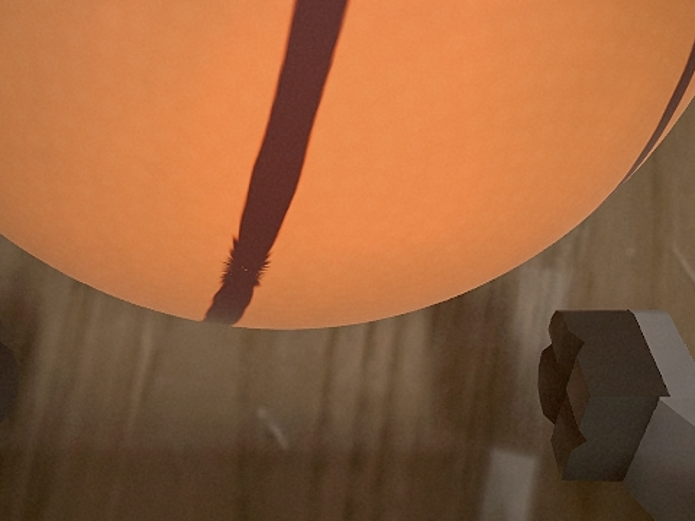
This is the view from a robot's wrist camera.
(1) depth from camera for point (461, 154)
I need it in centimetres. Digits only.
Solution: 7
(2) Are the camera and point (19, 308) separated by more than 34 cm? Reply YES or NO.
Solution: NO.
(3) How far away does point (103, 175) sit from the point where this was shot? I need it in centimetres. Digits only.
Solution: 7
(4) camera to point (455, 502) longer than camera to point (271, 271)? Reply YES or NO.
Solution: YES.
